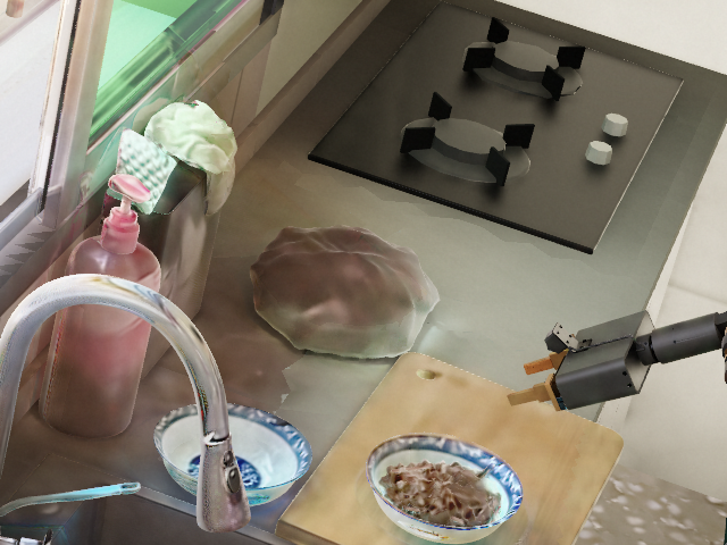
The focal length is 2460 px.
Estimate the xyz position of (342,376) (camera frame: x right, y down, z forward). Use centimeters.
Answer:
(-2.6, 12.7, 300.8)

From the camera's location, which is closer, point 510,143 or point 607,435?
point 607,435

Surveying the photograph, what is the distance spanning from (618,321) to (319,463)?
0.39m

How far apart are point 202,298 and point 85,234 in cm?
30.4

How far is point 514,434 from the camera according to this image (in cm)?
293.3

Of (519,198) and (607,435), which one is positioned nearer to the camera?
(607,435)

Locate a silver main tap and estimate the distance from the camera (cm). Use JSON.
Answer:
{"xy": [217, 517], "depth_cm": 229.9}

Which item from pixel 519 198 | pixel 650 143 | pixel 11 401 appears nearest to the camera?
pixel 11 401

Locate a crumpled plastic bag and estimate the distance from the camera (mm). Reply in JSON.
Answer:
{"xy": [317, 307], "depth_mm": 3019}

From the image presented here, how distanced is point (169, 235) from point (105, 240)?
117mm

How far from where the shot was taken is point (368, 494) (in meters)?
2.75

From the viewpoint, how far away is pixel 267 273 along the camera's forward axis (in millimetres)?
3060

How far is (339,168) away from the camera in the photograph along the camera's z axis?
3502mm

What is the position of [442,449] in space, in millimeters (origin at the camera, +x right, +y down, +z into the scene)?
(89, 199, 2774)

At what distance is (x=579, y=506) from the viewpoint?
2.83 m

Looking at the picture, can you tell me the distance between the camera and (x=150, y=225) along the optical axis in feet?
9.10

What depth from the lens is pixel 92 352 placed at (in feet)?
8.91

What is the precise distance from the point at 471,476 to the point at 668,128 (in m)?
1.30

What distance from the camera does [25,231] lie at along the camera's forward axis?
8.860 ft

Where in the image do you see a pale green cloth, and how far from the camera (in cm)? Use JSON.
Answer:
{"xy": [206, 135], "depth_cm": 290.4}
